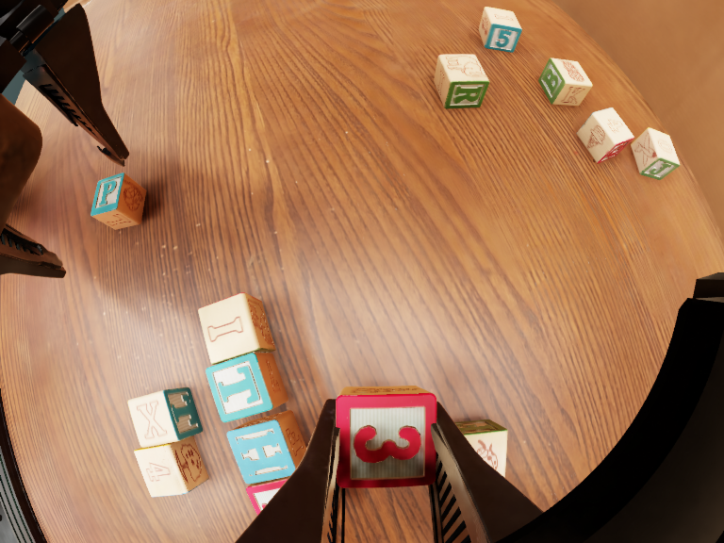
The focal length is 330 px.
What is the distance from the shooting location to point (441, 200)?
0.20 meters

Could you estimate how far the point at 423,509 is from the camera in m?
0.16

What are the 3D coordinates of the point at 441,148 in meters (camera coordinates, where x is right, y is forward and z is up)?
(0.054, 0.211, 0.084)

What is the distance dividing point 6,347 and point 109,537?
214 millimetres

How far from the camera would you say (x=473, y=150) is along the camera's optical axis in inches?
8.27

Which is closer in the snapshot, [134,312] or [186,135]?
[134,312]

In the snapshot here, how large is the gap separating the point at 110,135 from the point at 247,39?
23.0 cm

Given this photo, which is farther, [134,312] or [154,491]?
[134,312]

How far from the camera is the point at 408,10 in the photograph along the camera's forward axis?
0.835ft

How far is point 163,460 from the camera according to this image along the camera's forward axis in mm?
140

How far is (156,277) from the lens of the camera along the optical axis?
0.20 m

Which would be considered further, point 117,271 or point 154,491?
point 117,271

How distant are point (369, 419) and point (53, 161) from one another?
0.41 meters

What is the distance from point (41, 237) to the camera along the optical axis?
215 mm

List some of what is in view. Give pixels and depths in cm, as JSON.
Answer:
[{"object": "red topped block", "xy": [373, 437], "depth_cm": 8.8}, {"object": "blue topped block", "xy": [279, 446], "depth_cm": 14.1}]

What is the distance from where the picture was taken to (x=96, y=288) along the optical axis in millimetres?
198

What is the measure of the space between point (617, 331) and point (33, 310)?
476 millimetres

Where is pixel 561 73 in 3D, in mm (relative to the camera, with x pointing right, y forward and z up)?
(155, 193, 154)
